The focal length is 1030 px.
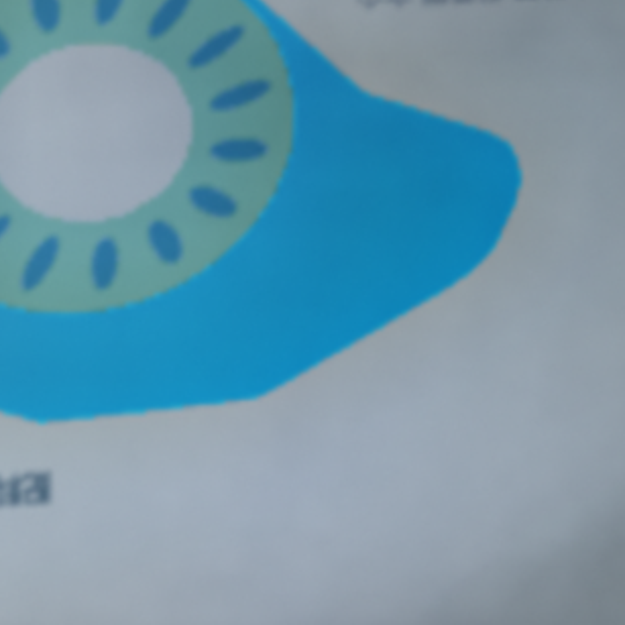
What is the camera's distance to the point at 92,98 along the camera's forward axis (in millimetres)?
62

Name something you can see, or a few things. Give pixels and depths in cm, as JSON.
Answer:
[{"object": "milk carton", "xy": [281, 485], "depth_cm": 6.7}]

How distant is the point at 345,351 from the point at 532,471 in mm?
15

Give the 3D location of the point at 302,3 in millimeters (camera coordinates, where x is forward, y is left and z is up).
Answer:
(64, 1, 19)

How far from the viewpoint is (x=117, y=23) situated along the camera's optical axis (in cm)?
6.2

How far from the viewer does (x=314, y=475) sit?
68mm

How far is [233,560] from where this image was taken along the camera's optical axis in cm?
6.8

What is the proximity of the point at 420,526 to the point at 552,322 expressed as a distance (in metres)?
0.016

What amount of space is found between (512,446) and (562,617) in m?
0.013

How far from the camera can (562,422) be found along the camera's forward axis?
70 millimetres

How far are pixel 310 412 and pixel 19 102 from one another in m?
0.027

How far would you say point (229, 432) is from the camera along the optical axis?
0.066 m

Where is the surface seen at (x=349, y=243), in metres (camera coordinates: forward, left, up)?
(0.066, -0.002, 0.004)

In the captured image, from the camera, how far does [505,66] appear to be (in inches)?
2.61

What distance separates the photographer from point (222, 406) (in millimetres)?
66
